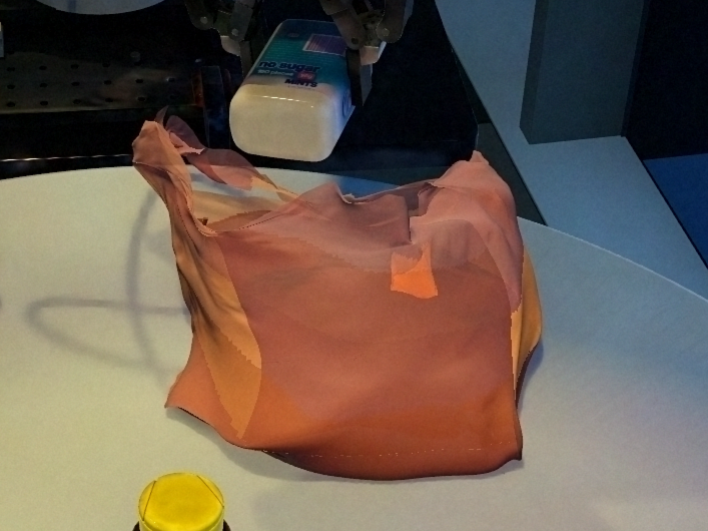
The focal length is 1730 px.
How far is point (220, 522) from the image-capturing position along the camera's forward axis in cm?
80.8

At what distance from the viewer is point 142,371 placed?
1.034m

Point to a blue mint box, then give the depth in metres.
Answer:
[279, 108], 0.940 metres

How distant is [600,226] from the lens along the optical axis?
9.471 feet

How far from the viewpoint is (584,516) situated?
963 mm

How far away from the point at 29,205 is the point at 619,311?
0.394m

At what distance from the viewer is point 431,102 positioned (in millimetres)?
1412

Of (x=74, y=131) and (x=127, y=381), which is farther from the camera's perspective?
(x=74, y=131)

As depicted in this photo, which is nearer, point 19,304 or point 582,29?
point 19,304

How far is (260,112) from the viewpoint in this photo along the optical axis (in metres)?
0.944

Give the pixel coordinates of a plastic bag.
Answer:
[307, 315]

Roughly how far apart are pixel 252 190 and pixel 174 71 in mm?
263

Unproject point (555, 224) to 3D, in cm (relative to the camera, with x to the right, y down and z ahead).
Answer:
(33.5, -6.8, 288.5)

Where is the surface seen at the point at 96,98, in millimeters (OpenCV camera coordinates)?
(-204, -132, 1370)

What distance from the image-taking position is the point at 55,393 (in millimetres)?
1015

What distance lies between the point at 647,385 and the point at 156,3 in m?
0.577

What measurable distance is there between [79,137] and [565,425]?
1.680 feet

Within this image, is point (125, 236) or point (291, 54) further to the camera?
point (125, 236)

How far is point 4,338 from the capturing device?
1.049 m
